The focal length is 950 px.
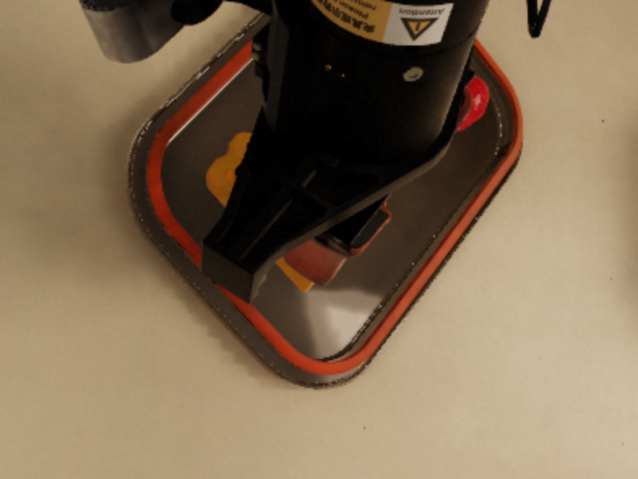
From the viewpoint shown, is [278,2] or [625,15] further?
[625,15]

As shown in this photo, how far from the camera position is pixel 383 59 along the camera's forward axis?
0.277 metres

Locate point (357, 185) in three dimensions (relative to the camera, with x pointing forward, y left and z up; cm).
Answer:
(31.9, -1.3, 1.8)

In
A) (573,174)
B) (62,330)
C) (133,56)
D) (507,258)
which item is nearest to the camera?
(133,56)

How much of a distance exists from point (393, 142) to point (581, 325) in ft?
0.914

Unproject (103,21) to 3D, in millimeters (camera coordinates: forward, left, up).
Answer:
(302, 69, 70)

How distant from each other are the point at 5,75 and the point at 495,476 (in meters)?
0.310

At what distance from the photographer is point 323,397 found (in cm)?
44.8

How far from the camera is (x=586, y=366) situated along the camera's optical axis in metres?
0.543

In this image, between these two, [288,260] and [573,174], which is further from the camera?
[573,174]

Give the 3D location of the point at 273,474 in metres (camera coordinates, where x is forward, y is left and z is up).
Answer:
(0.426, 0.020, -0.106)

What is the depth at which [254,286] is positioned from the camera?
299 millimetres

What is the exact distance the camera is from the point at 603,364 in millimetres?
550

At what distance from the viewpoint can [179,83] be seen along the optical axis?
43.6cm

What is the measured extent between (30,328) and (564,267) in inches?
12.06

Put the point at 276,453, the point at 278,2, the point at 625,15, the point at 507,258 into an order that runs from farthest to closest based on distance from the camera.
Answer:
the point at 625,15 > the point at 507,258 > the point at 276,453 > the point at 278,2

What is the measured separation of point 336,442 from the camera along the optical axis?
1.467 feet

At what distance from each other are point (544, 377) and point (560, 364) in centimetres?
1.5

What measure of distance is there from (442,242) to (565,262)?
0.102 metres

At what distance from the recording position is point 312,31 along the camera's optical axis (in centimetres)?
28.5

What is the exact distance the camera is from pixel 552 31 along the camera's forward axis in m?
0.578

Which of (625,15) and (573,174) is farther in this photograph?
(625,15)

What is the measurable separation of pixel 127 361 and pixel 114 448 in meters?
0.037
